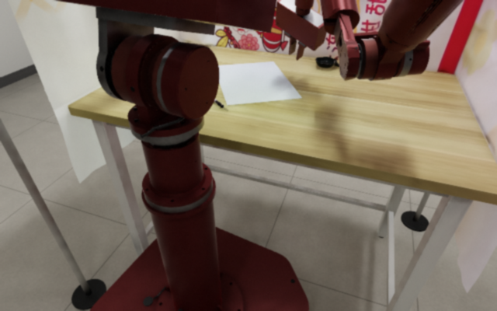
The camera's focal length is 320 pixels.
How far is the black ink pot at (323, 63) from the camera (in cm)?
106.7
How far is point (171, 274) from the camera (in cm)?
71.8
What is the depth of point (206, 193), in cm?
60.2
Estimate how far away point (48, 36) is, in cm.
74.7
